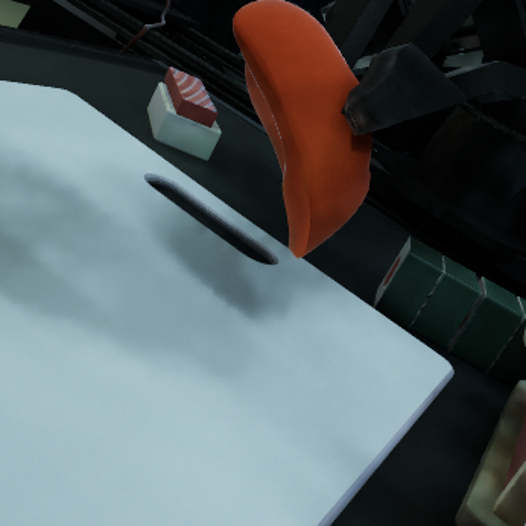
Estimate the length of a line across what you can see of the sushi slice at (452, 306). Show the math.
Real span ≈ 2.1 cm
Edge pixels: (430, 294), (466, 315)
Span in pixels = √((466 − 430)² + (315 − 294)²) = 42 px
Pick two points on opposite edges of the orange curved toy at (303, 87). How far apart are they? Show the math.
Real span ≈ 7.9 cm
Edge pixels: (280, 0), (340, 227)
Span in pixels = √((340 − 280)² + (227 − 0)²) = 235 px
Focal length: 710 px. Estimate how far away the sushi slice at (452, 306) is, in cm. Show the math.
Distance = focal length × real span / span in pixels = 710 × 2.1 / 42 = 35.5 cm
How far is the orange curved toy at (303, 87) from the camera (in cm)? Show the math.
Distance = focal length × real span / span in pixels = 710 × 7.9 / 235 = 23.9 cm
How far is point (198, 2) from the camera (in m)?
0.953
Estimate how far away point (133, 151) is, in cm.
38.4
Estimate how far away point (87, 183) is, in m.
0.314
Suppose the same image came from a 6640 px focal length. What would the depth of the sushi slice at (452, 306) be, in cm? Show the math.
Distance = focal length × real span / span in pixels = 6640 × 2.1 / 42 = 332.0 cm
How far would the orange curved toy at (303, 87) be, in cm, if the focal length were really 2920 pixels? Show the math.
Distance = focal length × real span / span in pixels = 2920 × 7.9 / 235 = 98.2 cm
